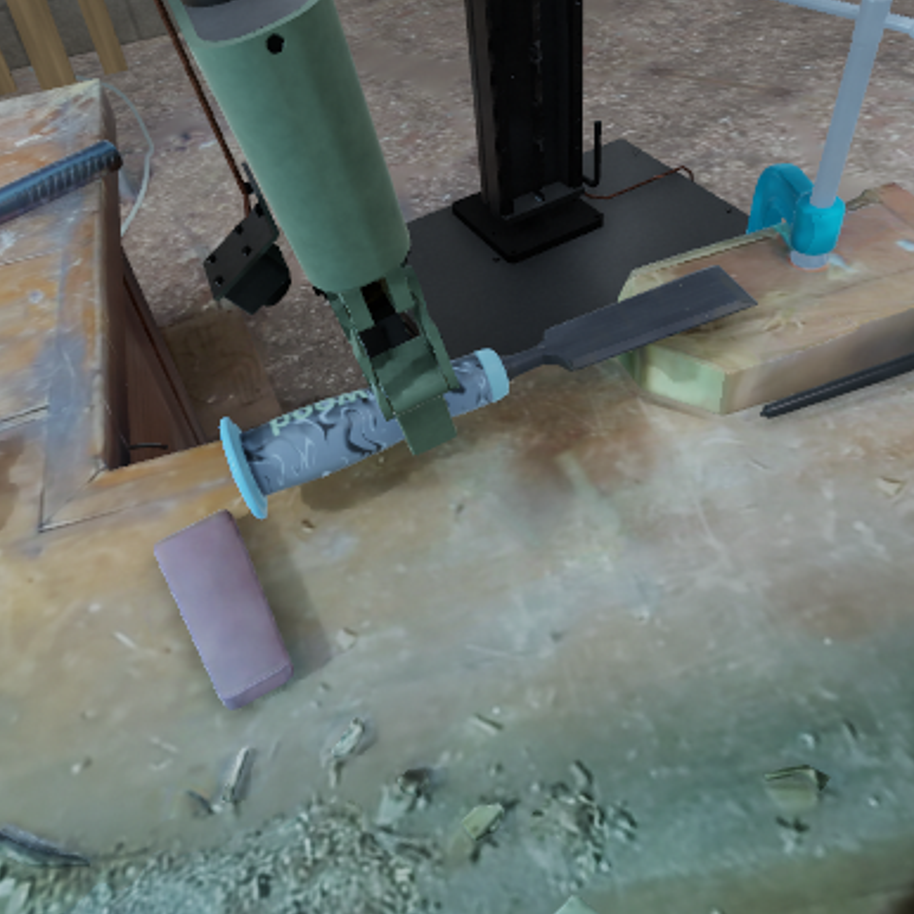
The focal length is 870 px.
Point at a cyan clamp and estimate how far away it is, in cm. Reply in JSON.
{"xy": [820, 230], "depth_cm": 44.1}
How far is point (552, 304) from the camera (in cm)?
121.6
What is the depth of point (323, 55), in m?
0.249
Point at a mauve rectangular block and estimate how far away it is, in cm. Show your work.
Location: (230, 652)
Opposite edges: (187, 628), (265, 593)
Span in the image = sqrt((265 - 187)^2 + (628 - 593)^2) = 85 px
Physical span ≈ 3.7 cm
Depth = focal length * physical span / span in the image = 870 * 3.7 / 85 = 37.9 cm
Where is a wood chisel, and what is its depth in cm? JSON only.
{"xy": [496, 372], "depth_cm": 40.9}
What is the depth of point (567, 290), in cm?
123.4
